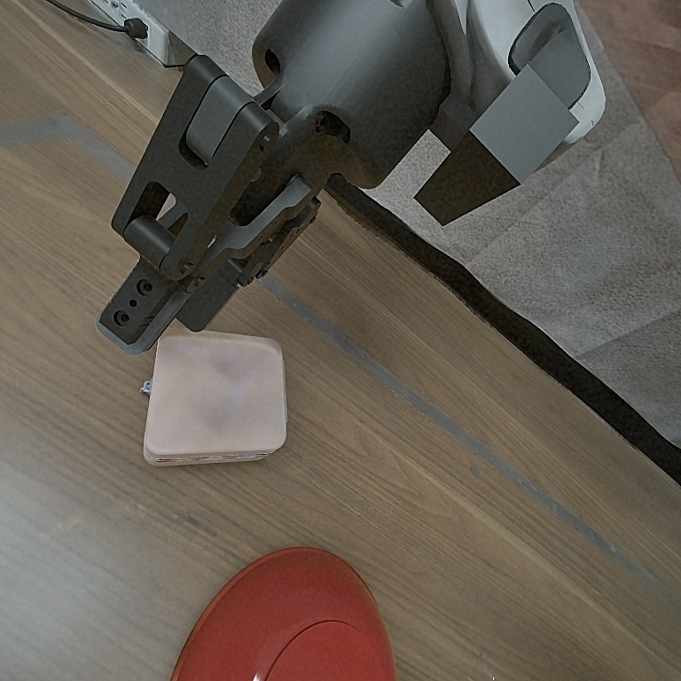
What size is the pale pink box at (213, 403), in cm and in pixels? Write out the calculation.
Actual size ≈ 10.5 cm
Edge pixels: (209, 330), (217, 462)
Apparent size = √((217 - 209)² + (462 - 330)²) = 132 px
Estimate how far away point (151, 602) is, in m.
0.211
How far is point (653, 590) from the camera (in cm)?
45.6
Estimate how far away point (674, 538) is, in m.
0.545
